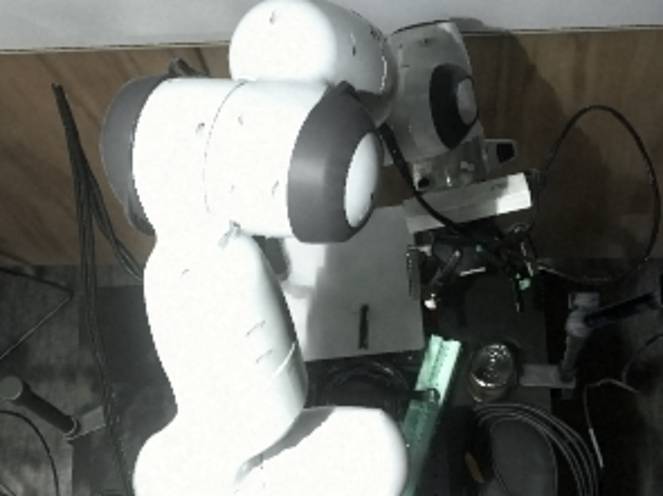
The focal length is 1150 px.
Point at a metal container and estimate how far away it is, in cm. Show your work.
Position in the image: (502, 378)
Edge pixels: (492, 341), (492, 401)
Span in pixels = 401 - 341 = 60 px
Actual span ≈ 7.7 cm
Depth = focal length * actual span / span in pixels = 1150 * 7.7 / 60 = 147.6 cm
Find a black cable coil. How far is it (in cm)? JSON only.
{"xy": [578, 476], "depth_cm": 139.5}
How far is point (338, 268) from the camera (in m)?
1.469
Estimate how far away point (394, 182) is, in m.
2.071
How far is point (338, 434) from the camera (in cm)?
101.7
